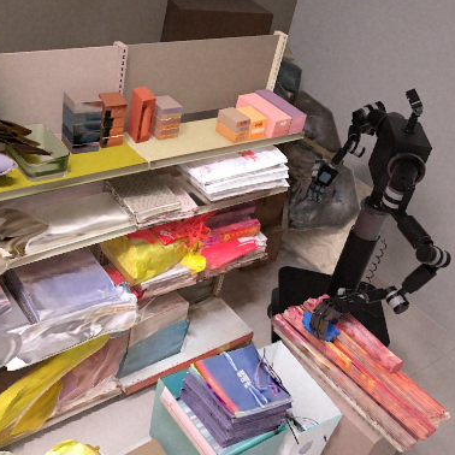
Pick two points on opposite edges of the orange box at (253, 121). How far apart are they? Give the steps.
Actual size: about 16.5 cm
Edges: (248, 105), (260, 138)
Size in pixels = sqrt((260 - 248)^2 + (138 - 105)^2) = 35 px
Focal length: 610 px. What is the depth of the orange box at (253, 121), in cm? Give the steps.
Distance = focal length * actual size / size in pixels = 610 * 16.5 / 35 = 287.6 cm
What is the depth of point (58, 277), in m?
2.549
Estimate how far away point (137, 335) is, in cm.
304.1
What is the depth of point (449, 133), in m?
3.800
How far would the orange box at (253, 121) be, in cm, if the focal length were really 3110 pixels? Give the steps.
Distance = focal length * actual size / size in pixels = 3110 * 16.5 / 35 = 1466.1 cm
